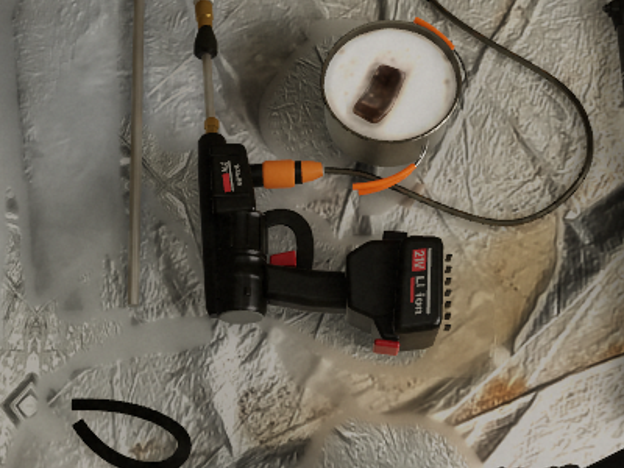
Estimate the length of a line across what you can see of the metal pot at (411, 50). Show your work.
Real size ≈ 14.0 cm
Edges: (365, 23), (422, 159)
Apparent size = √((422 - 365)² + (159 - 23)²) = 147 px
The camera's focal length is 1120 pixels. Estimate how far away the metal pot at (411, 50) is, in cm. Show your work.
Distance = focal length · real size / apparent size = 1120 · 14.0 / 147 = 106.7 cm
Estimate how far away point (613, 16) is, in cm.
107.4
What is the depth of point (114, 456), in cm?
100.8
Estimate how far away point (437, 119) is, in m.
1.02
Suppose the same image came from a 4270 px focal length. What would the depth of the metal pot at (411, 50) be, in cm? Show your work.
Distance = focal length · real size / apparent size = 4270 · 14.0 / 147 = 406.7 cm
